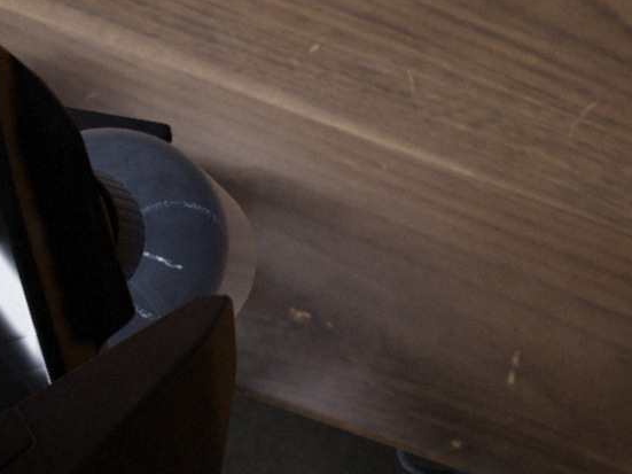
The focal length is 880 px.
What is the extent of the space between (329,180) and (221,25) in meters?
0.075

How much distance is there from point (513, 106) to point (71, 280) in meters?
0.227

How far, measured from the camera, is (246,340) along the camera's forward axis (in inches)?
13.44

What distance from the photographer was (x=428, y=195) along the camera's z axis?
343mm

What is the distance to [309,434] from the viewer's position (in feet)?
3.938

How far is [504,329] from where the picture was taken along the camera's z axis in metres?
0.339

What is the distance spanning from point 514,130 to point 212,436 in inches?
10.69

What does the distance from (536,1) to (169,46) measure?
0.148m

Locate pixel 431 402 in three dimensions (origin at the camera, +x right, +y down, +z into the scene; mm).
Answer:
(45, 64, 338)

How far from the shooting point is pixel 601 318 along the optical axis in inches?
13.33

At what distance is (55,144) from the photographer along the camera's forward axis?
0.170 meters

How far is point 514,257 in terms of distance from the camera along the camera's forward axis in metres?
0.341

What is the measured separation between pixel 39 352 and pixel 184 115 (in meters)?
0.213

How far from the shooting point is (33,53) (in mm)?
350

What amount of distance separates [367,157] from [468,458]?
0.402ft

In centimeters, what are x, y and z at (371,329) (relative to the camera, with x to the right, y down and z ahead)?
(2.2, 3.6, 34.0)

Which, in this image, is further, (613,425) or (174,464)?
(613,425)

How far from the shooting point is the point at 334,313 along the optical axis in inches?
13.43

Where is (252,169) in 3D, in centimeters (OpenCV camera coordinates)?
(-2.4, -2.7, 34.5)

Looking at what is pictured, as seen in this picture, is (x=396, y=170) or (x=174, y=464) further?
(x=396, y=170)
